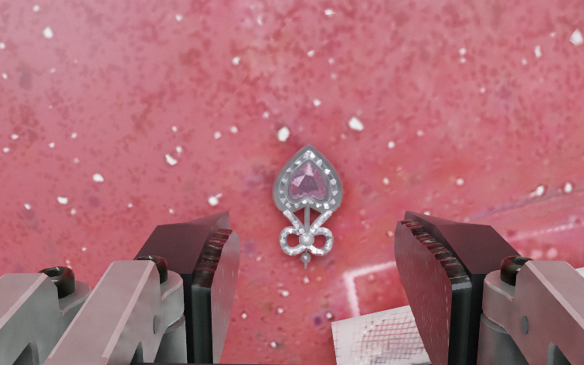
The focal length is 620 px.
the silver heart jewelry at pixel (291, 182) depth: 181 millimetres
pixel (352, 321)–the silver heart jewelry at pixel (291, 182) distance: 49 millimetres
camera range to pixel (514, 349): 91 millimetres
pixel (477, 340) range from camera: 102 millimetres
